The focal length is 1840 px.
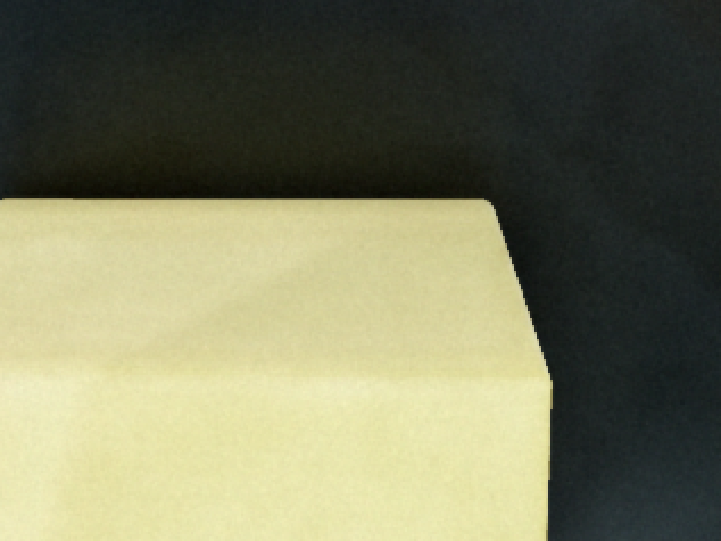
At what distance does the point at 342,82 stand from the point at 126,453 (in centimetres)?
4.0

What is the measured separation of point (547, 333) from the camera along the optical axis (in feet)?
0.438

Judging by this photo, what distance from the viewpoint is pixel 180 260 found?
0.375ft

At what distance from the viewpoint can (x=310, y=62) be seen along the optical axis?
0.127 meters

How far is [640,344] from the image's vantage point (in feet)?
0.440

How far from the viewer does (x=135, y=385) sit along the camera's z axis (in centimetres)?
9.6

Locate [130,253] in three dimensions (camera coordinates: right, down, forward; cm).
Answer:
(-1.4, -0.1, 11.6)

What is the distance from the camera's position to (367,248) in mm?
117

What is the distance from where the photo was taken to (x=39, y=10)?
126 millimetres

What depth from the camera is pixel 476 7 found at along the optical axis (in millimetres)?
127

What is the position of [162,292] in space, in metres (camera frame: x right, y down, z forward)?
(-0.012, 0.001, 0.108)

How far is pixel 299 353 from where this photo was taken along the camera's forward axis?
3.88 inches

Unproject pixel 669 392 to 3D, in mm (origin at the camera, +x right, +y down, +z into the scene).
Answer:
(23, 9, 135)
